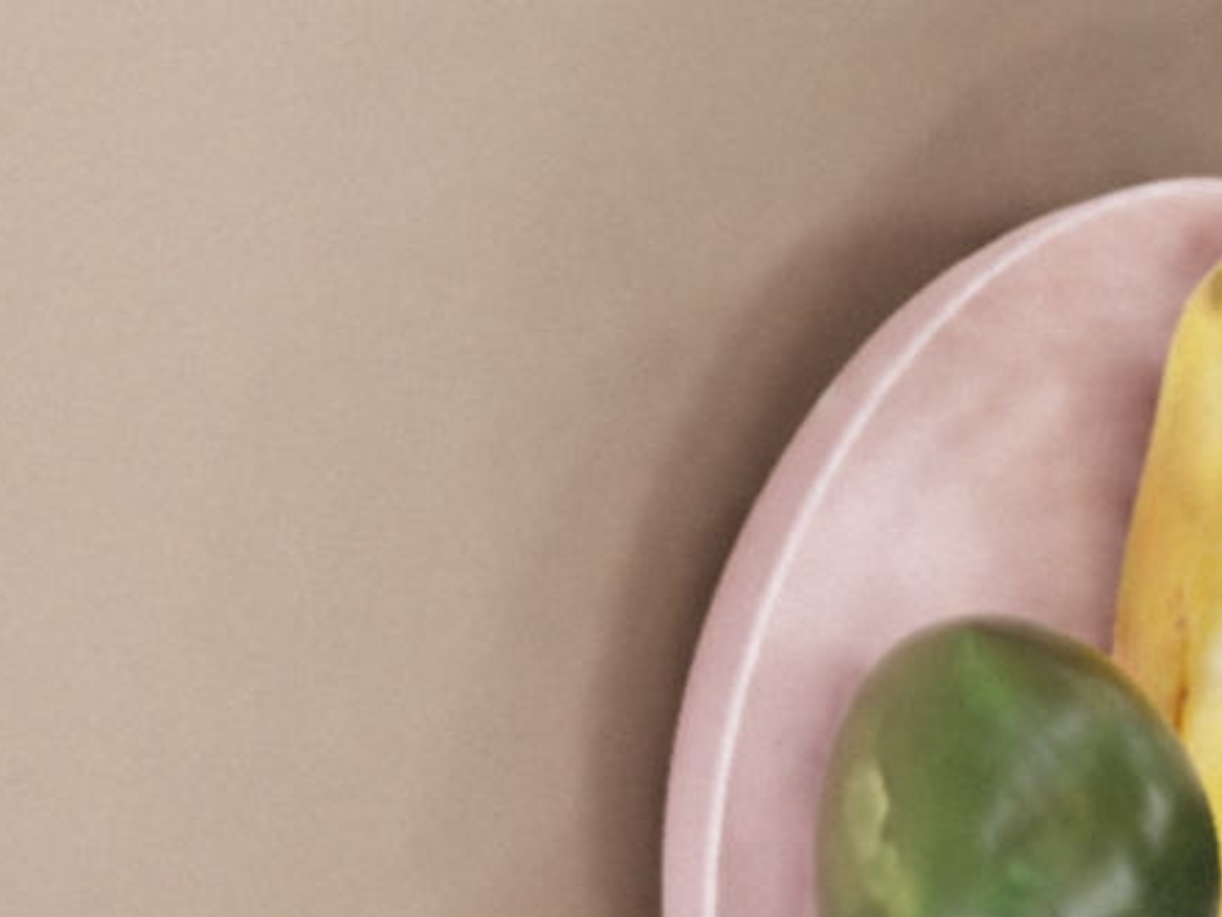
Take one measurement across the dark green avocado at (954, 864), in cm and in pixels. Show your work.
Real span ≈ 6.4 cm
Edges: (812, 872), (1218, 850)
Apparent span = √((1218 − 812)² + (872 − 850)²) = 407 px
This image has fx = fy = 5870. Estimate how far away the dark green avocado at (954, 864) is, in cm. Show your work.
Distance from the camera = focal length × real span / apparent span = 5870 × 6.4 / 407 = 92.3 cm
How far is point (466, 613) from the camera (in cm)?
87.8
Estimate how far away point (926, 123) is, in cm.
92.6
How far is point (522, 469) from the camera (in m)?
0.879
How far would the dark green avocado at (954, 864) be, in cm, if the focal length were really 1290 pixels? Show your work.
Distance from the camera = focal length × real span / apparent span = 1290 × 6.4 / 407 = 20.3 cm
